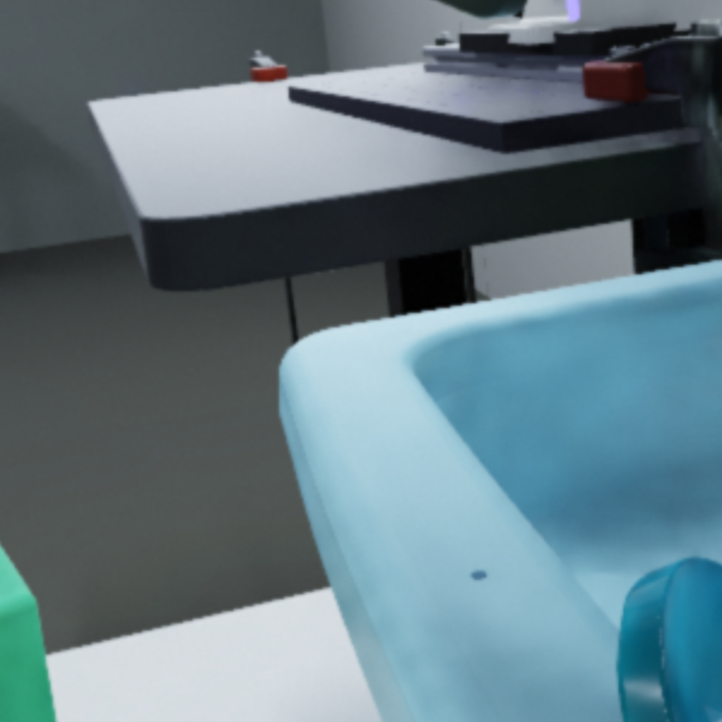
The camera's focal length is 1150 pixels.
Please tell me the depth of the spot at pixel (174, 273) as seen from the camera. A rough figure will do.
Approximately 39cm

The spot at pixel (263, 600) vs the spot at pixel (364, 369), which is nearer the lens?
The spot at pixel (364, 369)

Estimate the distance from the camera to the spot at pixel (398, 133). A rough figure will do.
Approximately 56cm

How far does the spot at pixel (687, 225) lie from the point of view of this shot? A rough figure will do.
Approximately 57cm

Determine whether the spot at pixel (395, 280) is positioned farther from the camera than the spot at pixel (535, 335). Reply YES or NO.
YES

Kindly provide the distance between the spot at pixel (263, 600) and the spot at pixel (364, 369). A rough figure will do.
Approximately 155cm

